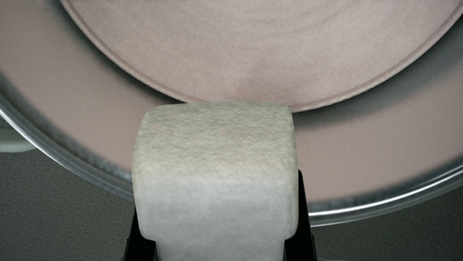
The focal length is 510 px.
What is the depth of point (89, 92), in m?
0.227
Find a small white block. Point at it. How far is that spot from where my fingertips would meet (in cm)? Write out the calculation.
Where the fingertips would meet: pixel (222, 193), depth ≈ 13.7 cm
Small white block: pixel (228, 196), depth ≈ 10.2 cm
Ahead = object depth - fingertip depth = 10.2 - 13.7 = -3.5 cm
Right of the fingertips ≈ 0.2 cm
Down from the fingertips ≈ -0.4 cm
Distance = √(ahead² + right² + down²) = √((-3.5)² + 0.2² + (-0.4)²) = 3.5 cm
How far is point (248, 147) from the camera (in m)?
0.104
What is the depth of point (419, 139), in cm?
23.0
